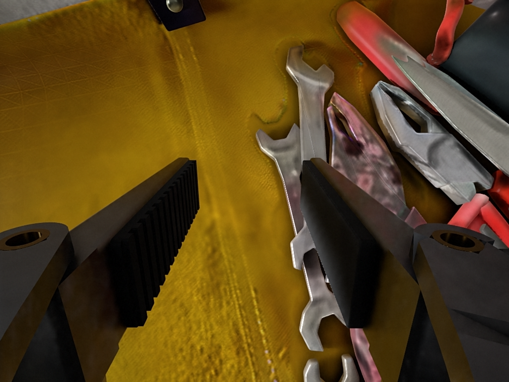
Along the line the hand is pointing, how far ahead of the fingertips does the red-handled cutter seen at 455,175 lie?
3.8 centimetres
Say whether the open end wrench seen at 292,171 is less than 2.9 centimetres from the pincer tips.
Nope
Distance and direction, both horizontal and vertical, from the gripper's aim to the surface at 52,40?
Left: 11.6 centimetres, up: 6.3 centimetres
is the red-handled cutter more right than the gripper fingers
Yep
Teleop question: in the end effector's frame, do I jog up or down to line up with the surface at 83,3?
Up
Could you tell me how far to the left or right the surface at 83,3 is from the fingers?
Left: 8.9 centimetres
